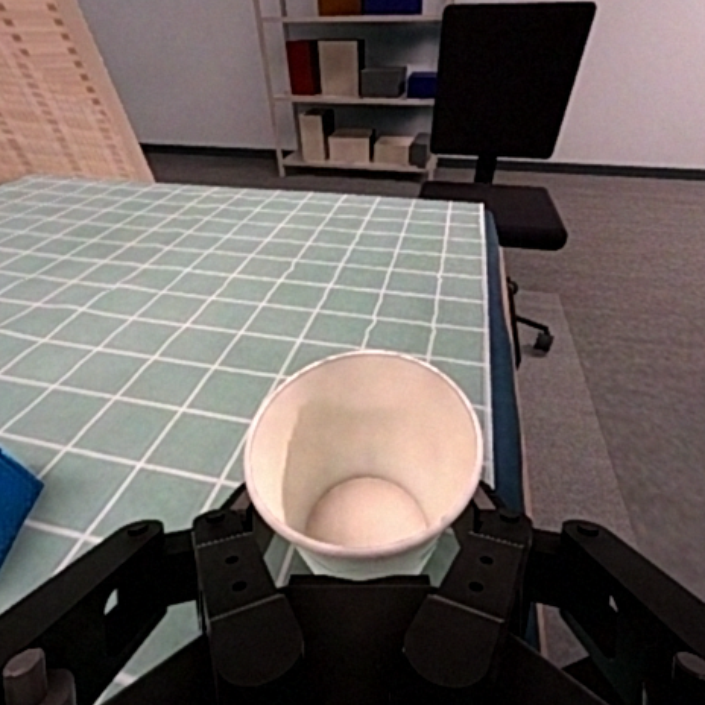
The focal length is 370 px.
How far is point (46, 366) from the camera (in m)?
0.254
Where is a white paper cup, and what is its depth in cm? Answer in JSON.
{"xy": [359, 490], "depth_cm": 18.0}
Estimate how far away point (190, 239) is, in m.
0.401
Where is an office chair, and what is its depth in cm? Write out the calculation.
Position in the image: (486, 69)
Opposite edges: (433, 109), (560, 126)
Span in pixels = √((560 - 433)² + (126 - 109)²) = 128 px
Real span ≈ 42.4 cm
Depth = focal length · real span / span in pixels = 370 · 42.4 / 128 = 122.6 cm
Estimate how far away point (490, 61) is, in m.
1.134
